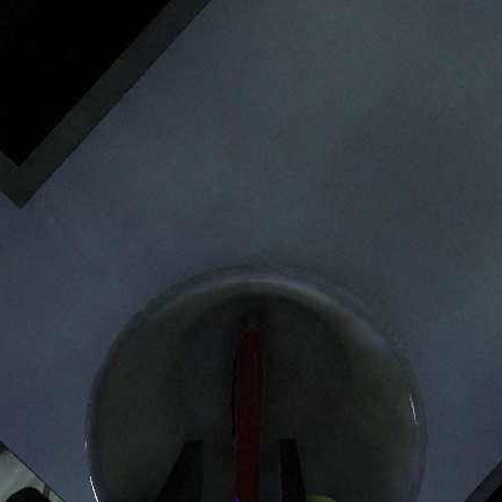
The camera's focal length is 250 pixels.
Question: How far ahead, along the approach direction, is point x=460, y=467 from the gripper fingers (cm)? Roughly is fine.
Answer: Approx. 5 cm.

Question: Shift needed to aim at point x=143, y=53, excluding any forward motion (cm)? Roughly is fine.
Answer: Left: 7 cm, up: 22 cm.

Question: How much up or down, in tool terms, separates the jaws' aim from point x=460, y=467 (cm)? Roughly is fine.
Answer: Down: 4 cm.

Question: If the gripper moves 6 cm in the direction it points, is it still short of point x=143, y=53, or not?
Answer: Nope.

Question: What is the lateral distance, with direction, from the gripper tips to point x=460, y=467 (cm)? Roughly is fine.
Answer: Right: 13 cm.

